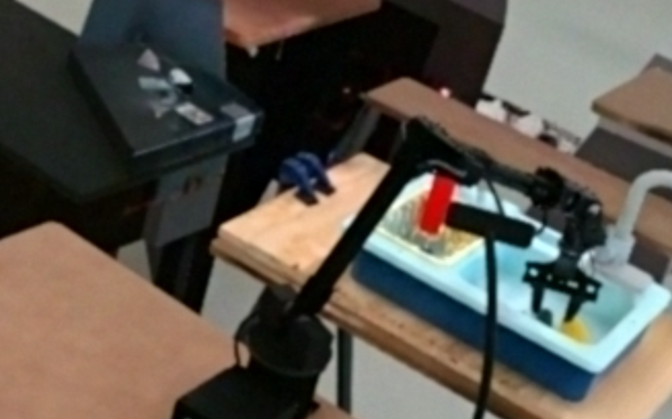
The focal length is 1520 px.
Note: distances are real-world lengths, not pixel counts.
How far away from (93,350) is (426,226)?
0.53 m

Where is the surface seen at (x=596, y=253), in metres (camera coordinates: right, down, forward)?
(0.348, 0.059, 2.006)

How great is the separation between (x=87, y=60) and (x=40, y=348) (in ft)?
2.82

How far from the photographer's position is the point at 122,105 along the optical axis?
2.40m

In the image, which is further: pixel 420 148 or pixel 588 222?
pixel 588 222

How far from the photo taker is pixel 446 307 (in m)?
1.95

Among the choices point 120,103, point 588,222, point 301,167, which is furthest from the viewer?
point 120,103

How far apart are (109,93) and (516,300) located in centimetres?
78.1

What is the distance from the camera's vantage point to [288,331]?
174.9cm

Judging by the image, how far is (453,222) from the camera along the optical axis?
153.6cm

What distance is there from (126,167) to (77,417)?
0.71 metres

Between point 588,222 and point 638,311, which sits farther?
point 638,311

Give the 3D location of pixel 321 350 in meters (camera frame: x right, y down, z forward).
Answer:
(-0.016, 0.156, 1.682)

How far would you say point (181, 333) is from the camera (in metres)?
1.85

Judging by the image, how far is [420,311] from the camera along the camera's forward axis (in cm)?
197.7

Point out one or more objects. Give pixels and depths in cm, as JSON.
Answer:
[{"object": "black case", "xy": [153, 120], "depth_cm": 238.6}, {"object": "yellow dish rack", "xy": [459, 243], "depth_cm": 208.3}]

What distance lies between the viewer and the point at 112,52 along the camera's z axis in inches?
100.71

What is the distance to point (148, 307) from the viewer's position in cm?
187.7
